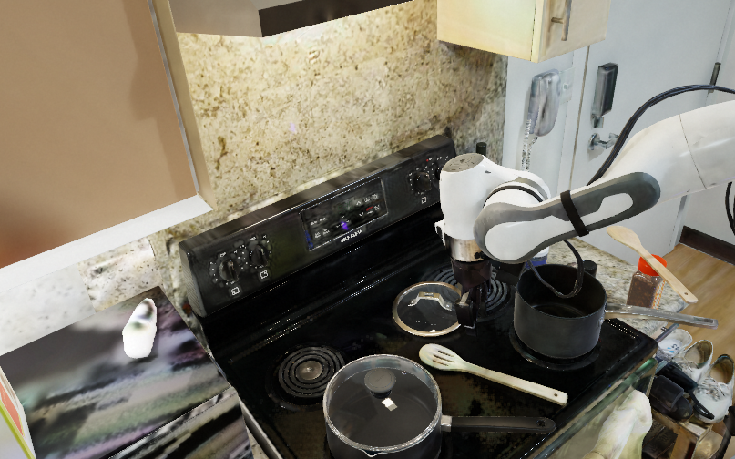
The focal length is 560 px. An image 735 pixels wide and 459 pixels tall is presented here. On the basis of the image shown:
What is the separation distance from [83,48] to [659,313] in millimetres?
1082

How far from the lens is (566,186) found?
205.9 centimetres

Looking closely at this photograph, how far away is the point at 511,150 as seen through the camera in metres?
1.789

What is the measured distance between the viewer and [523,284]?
1254 millimetres

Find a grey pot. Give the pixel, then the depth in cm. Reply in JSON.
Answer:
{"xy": [587, 308], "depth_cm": 125.5}

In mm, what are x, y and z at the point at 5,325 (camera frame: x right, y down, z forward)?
(-666, 177, 1019)

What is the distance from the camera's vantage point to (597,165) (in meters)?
2.129

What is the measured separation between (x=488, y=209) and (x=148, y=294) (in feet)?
2.202

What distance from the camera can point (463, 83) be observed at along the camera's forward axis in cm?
150.5

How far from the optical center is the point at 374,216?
1356 millimetres

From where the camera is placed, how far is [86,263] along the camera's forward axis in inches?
42.07

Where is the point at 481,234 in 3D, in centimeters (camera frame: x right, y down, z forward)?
(17.2, 0.7, 86.2)

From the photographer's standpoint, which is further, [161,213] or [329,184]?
[329,184]

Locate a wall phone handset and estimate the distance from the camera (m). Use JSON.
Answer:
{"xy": [544, 94], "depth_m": 1.672}

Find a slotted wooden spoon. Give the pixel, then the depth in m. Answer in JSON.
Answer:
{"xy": [448, 362], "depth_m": 1.199}

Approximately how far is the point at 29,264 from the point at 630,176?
79.2 cm

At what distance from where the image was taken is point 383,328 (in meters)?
1.305

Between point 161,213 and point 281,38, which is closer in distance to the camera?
point 161,213

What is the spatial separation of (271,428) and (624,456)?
74.1 centimetres

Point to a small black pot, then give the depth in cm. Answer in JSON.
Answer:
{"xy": [428, 446], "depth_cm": 95.3}

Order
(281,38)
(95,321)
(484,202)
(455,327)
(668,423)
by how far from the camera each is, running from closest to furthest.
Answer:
(484,202) < (95,321) < (281,38) < (455,327) < (668,423)
